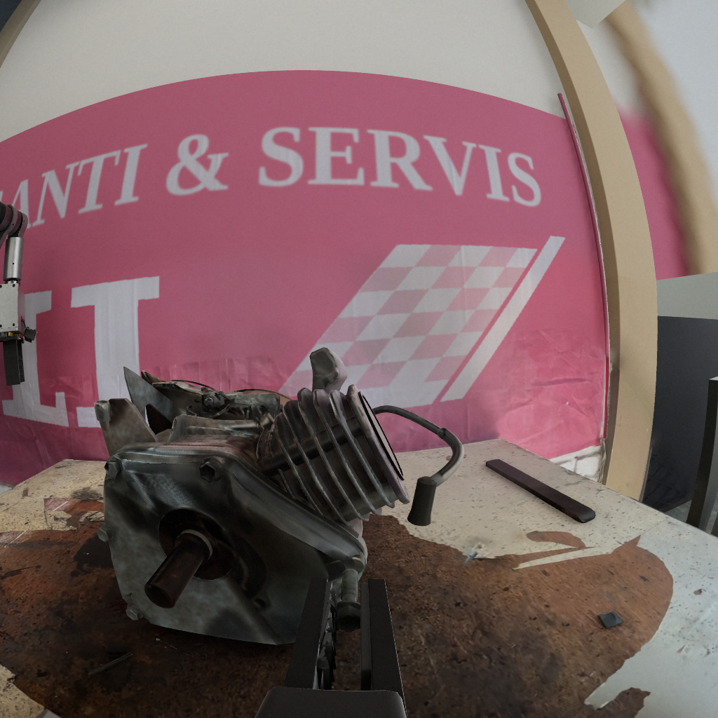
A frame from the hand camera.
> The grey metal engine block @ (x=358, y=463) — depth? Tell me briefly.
I'd estimate 21.7 cm.
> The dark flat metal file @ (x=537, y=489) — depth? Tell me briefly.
I'd estimate 45.0 cm.
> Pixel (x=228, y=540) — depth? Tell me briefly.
I'd estimate 19.4 cm.
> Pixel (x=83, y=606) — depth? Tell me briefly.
I'd estimate 19.7 cm.
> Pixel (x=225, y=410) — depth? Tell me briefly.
I'd estimate 27.0 cm.
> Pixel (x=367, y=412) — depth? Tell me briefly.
I'd estimate 22.9 cm.
